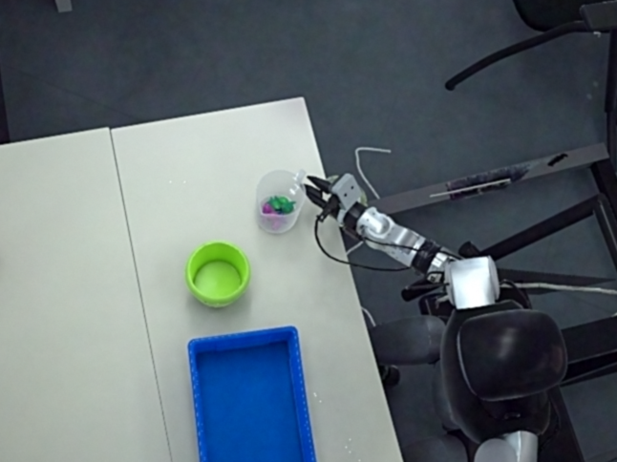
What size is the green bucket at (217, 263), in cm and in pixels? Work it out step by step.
True size ~ 11.8 cm
Edges: (194, 295), (241, 249)
Apparent size = sqrt((241 - 194)**2 + (295 - 249)**2) = 66 px
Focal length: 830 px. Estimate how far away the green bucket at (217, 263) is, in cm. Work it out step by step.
Depth = focal length * true size / apparent size = 830 * 11.8 / 66 = 148.4 cm
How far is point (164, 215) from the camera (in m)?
1.622
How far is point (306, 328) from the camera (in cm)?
158.2
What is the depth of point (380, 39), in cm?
273.9
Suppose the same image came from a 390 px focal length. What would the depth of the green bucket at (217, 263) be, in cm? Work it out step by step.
Depth = focal length * true size / apparent size = 390 * 11.8 / 66 = 69.7 cm
